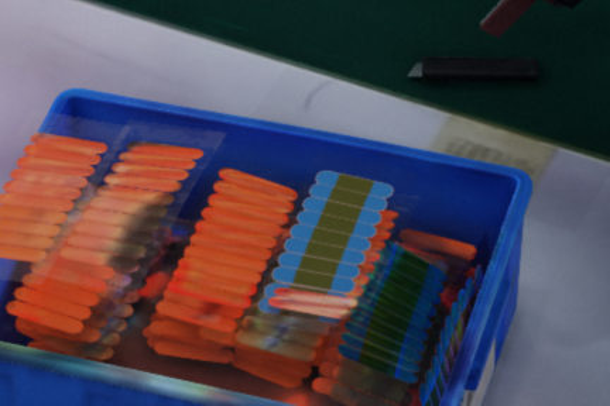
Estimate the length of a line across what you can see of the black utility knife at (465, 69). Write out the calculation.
True span: about 10.8 cm
Edges: (412, 69), (537, 69)
Apparent span = 537 - 412 = 125 px
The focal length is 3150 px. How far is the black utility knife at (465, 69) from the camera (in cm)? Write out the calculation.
Depth = focal length * true span / apparent span = 3150 * 10.8 / 125 = 272.2 cm
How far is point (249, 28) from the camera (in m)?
2.790
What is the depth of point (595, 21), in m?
2.771
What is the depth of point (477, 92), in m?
2.712
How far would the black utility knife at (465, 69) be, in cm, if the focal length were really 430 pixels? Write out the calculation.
Depth = focal length * true span / apparent span = 430 * 10.8 / 125 = 37.2 cm
